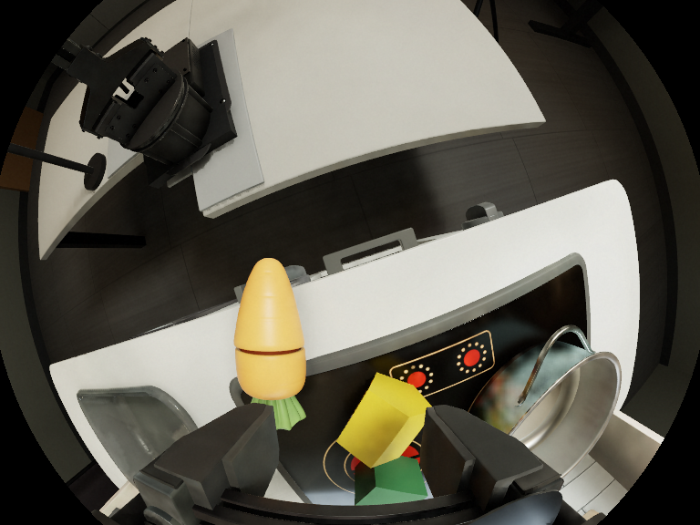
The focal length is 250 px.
Checking the yellow block at (394, 406) against pixel (187, 192), the farther from the camera turns out to be pixel (187, 192).
The depth at the carrot at (274, 306) is 4.3 inches.
The camera's distance to pixel (480, 241) comes out to 5.3 inches.
How much farther pixel (140, 298) is than pixel (434, 392) from the camera: 22.6 inches.
